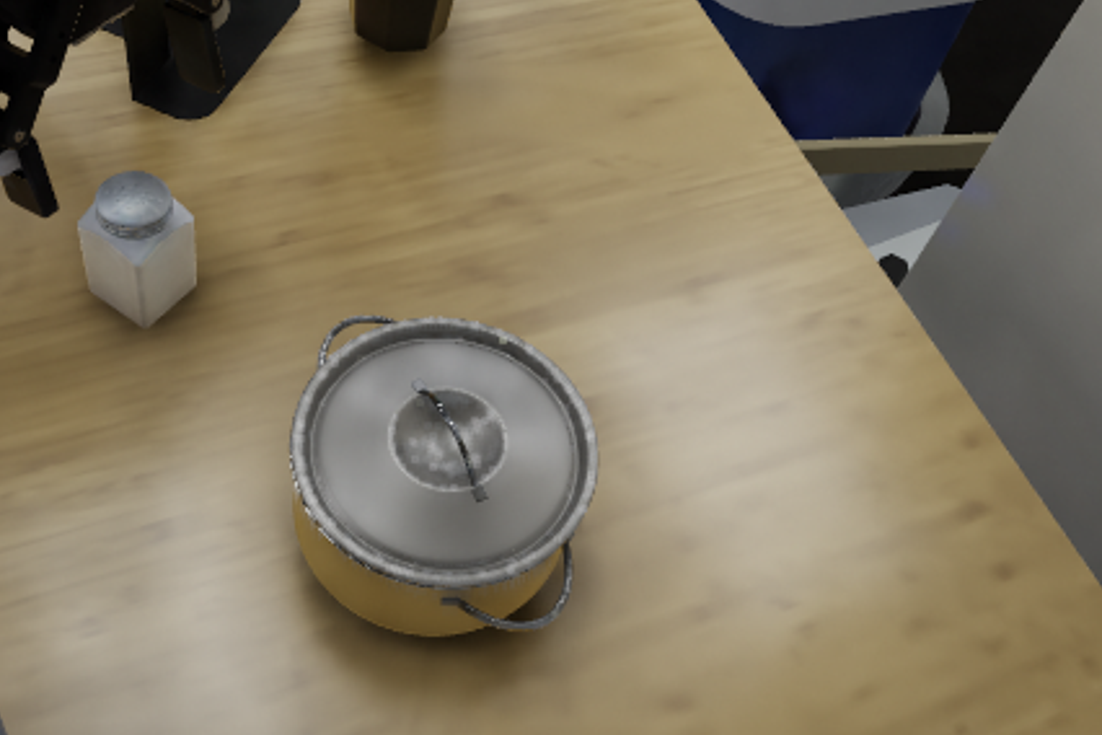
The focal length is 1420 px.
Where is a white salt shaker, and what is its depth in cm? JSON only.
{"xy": [146, 262], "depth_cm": 59.1}
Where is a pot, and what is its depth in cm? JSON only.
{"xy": [443, 609], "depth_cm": 54.1}
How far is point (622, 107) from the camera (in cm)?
77.1
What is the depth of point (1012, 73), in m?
2.156
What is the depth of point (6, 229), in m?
0.650
